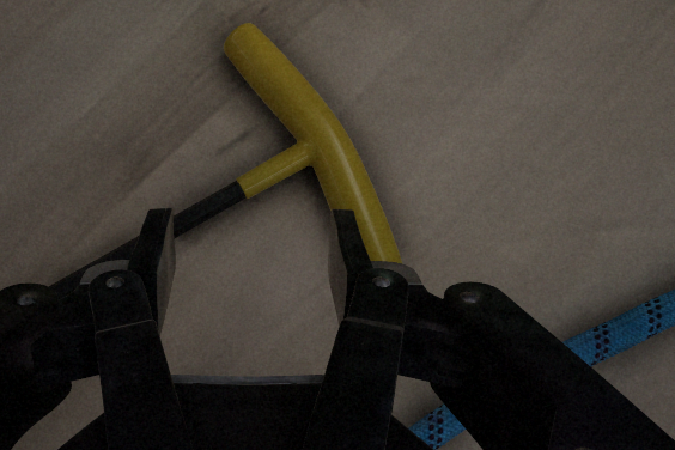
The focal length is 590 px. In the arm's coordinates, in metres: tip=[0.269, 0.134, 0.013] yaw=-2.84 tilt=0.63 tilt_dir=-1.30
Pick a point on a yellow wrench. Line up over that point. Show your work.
Yellow wrench: pixel (339, 166)
Where the gripper would land: (249, 256)
Offset right in the image ≈ 0.038 m
Offset up in the image ≈ 0.036 m
Image right, in the arm's axes = (cos(yaw), sin(yaw)) = (cos(-2.84), sin(-2.84)) = (-0.955, -0.297)
Image up, in the arm's axes = (-sin(yaw), cos(yaw)) = (0.297, -0.955)
Move = offset right × image right + offset up × image up = 0.038 × (-0.955, -0.297) + 0.036 × (0.297, -0.955) = (-0.026, -0.046) m
New position = tip + move = (0.269, 0.134) + (-0.026, -0.046) = (0.243, 0.088) m
Length of the move = √((-0.026)² + (-0.046)²) = 0.053 m
Lined up to begin with (within 0.02 m)? 0.053 ≥ 0.02, so no
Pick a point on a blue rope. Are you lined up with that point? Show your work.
Blue rope: pixel (602, 347)
Where the gripper would land: (249, 256)
Offset right in the image ≈ 0.146 m
Offset up in the image ≈ -0.038 m
Image right, in the arm's axes = (cos(yaw), sin(yaw)) = (cos(-2.84), sin(-2.84)) = (-0.955, -0.297)
Image up, in the arm's axes = (-sin(yaw), cos(yaw)) = (0.297, -0.955)
Move = offset right × image right + offset up × image up = 0.146 × (-0.955, -0.297) + (-0.038) × (0.297, -0.955) = (-0.151, -0.007) m
New position = tip + move = (0.269, 0.134) + (-0.151, -0.007) = (0.118, 0.127) m
Length of the move = √((-0.151)² + (-0.007)²) = 0.151 m
Lined up (within 0.02 m)? 0.151 ≥ 0.02, so no
